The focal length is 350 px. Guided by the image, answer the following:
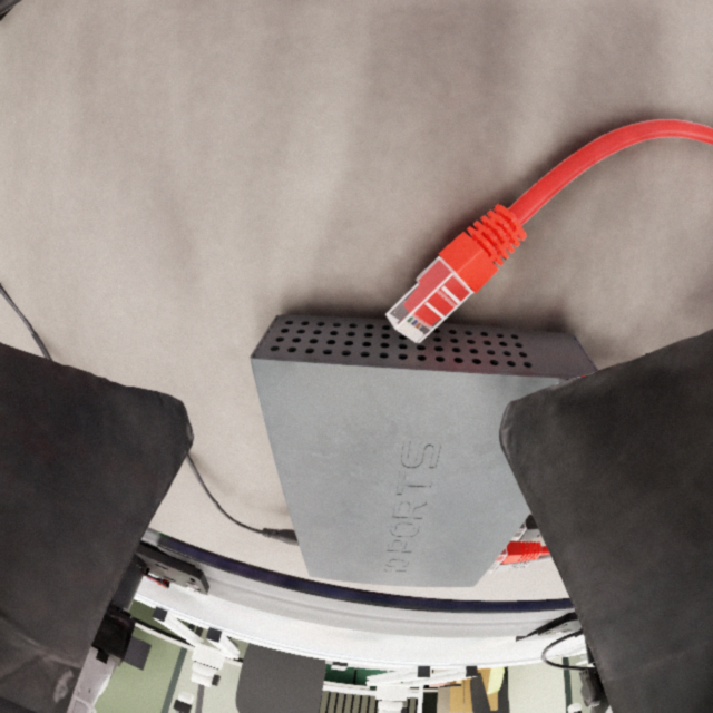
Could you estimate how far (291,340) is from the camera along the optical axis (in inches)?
3.92

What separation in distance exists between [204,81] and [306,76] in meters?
0.03

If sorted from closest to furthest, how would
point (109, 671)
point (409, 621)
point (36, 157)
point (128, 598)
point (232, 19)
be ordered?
point (232, 19) → point (36, 157) → point (109, 671) → point (128, 598) → point (409, 621)

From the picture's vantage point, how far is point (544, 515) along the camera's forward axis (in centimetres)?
5.6

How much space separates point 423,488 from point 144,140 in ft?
0.49

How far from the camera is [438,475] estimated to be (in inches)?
4.35

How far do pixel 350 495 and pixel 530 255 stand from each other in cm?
10.1

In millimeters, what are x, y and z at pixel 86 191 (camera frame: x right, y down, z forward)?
(-99, -61, 93)

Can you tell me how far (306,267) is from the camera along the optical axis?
0.10 metres

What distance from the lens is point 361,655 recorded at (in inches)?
21.29

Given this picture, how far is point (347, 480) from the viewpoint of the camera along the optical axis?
11.7 centimetres

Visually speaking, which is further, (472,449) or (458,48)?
(472,449)

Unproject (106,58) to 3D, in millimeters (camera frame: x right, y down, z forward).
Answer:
(-82, -98, 65)

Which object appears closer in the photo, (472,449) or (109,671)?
(472,449)

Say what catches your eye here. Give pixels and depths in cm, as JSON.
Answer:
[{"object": "red ethernet cable", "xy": [592, 153], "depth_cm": 6.7}, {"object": "red cable plug", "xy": [429, 295], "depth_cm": 8.6}]

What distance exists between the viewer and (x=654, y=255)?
0.274ft

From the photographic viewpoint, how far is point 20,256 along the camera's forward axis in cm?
11.0

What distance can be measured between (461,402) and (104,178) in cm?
13.8
